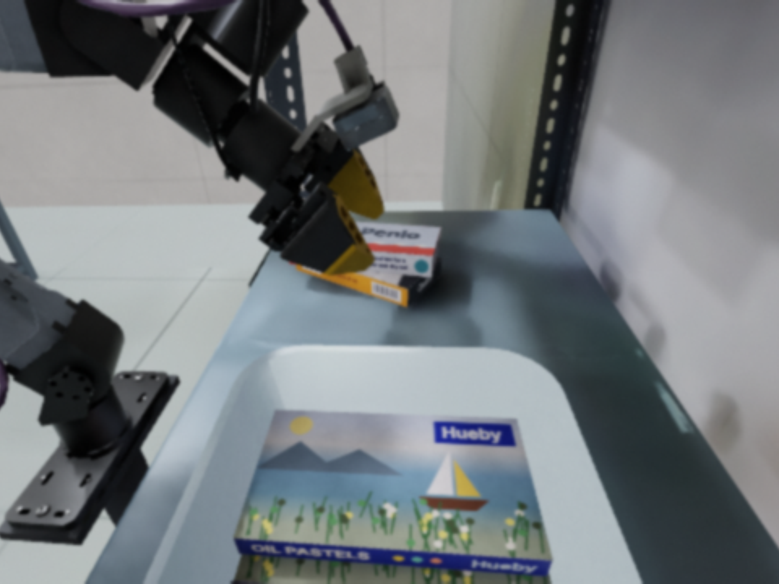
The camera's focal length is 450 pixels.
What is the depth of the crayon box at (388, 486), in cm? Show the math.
Actual size ≈ 15.5 cm
Edge pixels: (253, 477), (537, 498)
Apparent size = √((537 - 253)² + (498 - 477)²) = 285 px
Distance = focal length · actual size / apparent size = 450 · 15.5 / 285 = 24.5 cm
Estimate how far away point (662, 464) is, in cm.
28.9
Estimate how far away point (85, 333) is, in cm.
41.4
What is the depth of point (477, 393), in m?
0.303
